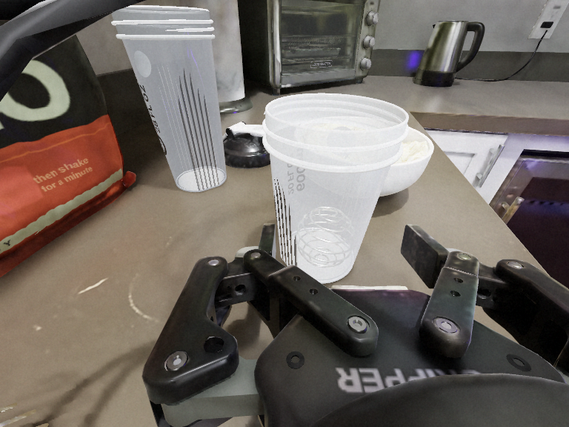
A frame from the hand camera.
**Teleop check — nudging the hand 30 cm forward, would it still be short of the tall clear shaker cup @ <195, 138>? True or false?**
False.

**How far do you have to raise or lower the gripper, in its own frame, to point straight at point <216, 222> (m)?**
The gripper should go 0.04 m down.

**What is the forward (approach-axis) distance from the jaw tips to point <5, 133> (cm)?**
5 cm along the approach axis.

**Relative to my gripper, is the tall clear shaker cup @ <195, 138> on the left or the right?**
That's left.

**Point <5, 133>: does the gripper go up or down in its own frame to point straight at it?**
It's up in the gripper's frame.

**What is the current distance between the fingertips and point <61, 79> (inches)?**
About 11 in from point <61, 79>.

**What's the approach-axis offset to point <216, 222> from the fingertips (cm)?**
9 cm ahead.

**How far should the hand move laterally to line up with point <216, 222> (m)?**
Best guess: 0.11 m to the left.

